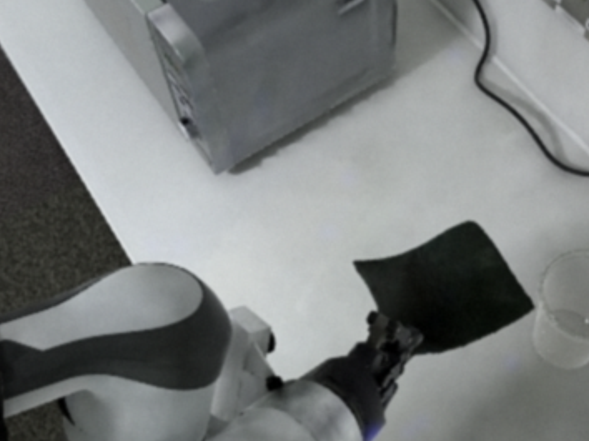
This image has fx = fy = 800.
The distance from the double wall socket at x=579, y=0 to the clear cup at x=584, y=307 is 35 cm.
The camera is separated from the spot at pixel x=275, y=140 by 106 cm.
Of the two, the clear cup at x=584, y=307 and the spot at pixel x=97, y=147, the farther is the spot at pixel x=97, y=147.
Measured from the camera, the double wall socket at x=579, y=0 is 89 cm away.
